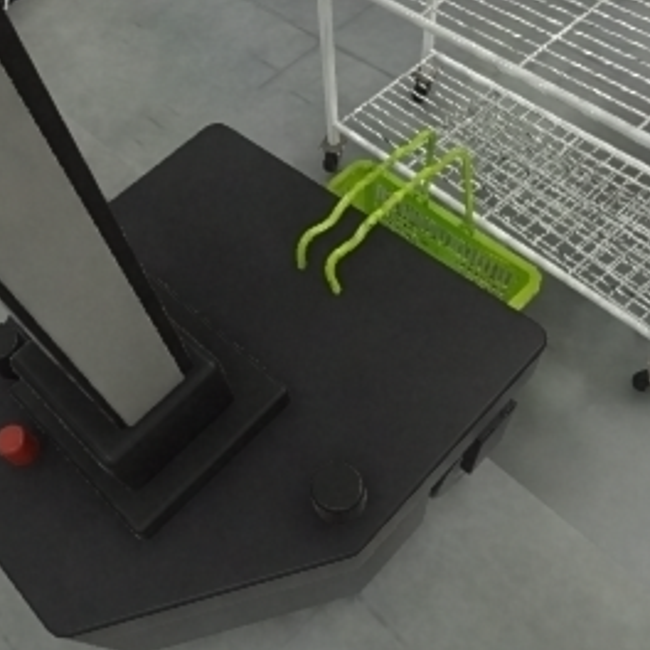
Which is nearer in depth, point (240, 60) or the green basket at (363, 195)? Answer in a sentence.
=> Pretty sure it's the green basket at (363, 195).
Which is nearer in depth, point (65, 459) or point (599, 523)? Answer in a sentence.
=> Pretty sure it's point (65, 459).
Which is nearer in depth, point (116, 328) or point (259, 75)? Answer in a sentence.
=> Pretty sure it's point (116, 328).
Which is nearer in depth, point (262, 48) or point (259, 176)? Answer in a sentence.
=> Pretty sure it's point (259, 176).
Estimate the distance that separates point (259, 176) and the green basket at (363, 195). (in cm) Answer in a sentence.
=> The distance is about 21.9 cm.
